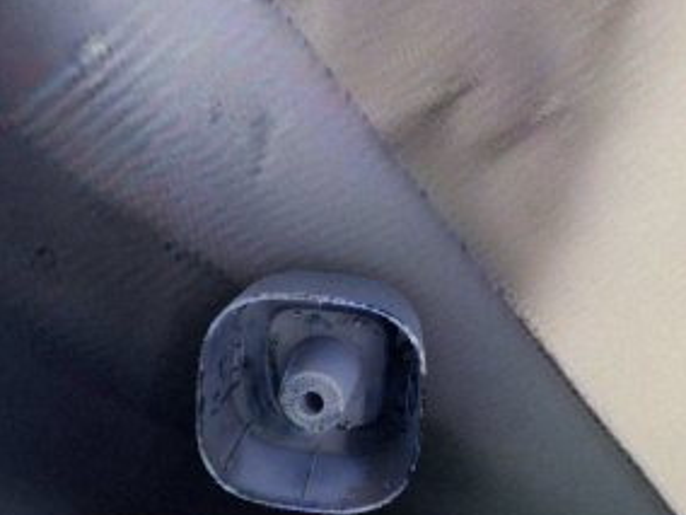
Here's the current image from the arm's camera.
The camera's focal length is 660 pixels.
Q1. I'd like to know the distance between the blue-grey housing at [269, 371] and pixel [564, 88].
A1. 16.1 centimetres

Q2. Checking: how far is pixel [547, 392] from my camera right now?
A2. 27.1 centimetres

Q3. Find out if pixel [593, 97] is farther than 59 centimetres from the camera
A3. no

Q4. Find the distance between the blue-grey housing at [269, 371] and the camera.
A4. 27.5 centimetres

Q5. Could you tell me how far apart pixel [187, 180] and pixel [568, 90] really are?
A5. 15.3 centimetres

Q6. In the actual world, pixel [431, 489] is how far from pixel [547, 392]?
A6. 6.6 centimetres

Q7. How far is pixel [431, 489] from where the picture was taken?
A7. 28.6 centimetres

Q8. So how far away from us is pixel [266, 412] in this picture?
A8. 28.5 centimetres

